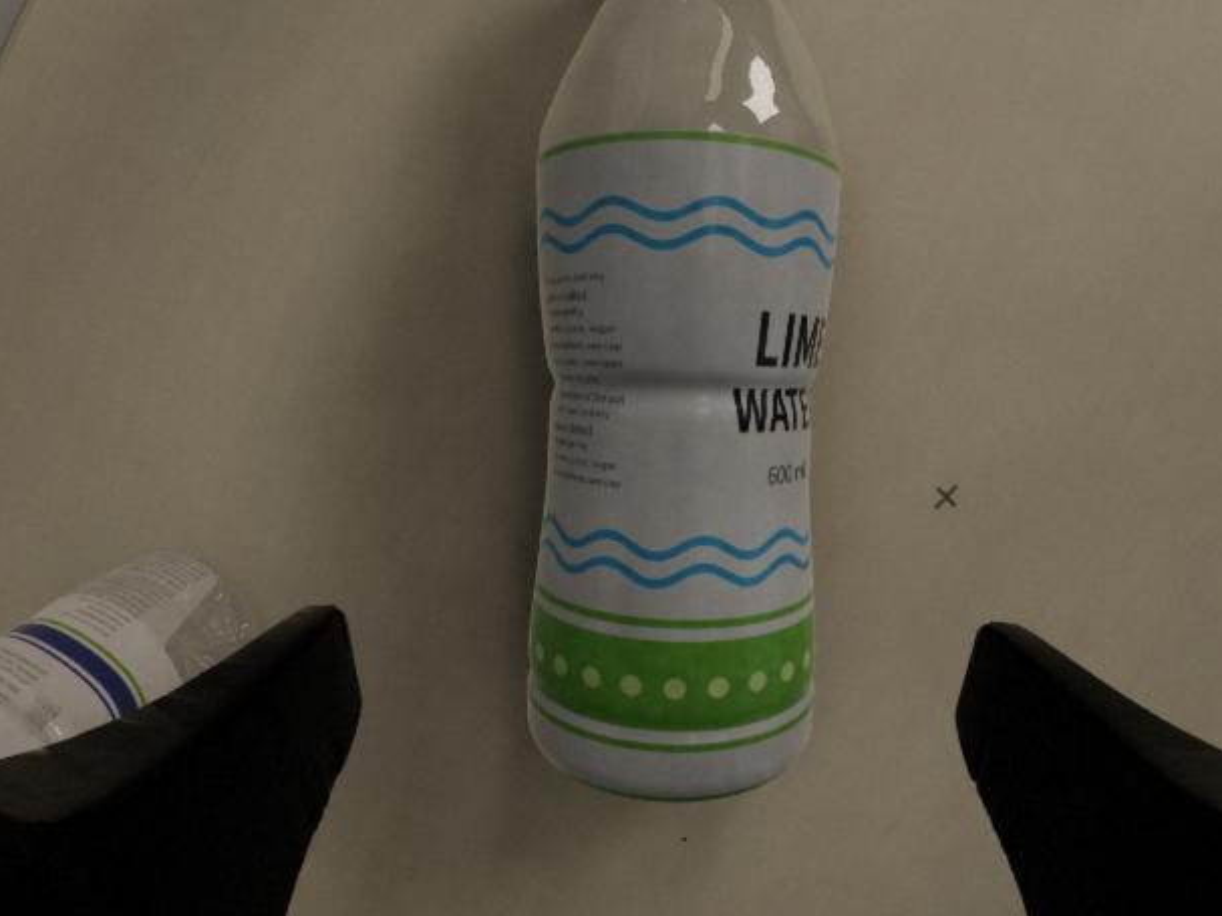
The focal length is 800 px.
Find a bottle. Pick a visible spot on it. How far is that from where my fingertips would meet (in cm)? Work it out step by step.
Where the fingertips would meet: pixel (664, 672), depth ≈ 12.1 cm
Bottle: pixel (659, 514), depth ≈ 15.8 cm
Ahead = object depth - fingertip depth = 15.8 - 12.1 = 3.7 cm
Right of the fingertips ≈ -0.1 cm
Down from the fingertips ≈ -2.4 cm
Straight-line distance = sqrt(ahead^2 + right^2 + down^2) = sqrt(3.7^2 + (-0.1)^2 + (-2.4)^2) = 4.4 cm
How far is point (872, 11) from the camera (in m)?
0.194
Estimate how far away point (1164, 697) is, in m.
0.241
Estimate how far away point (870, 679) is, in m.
0.237
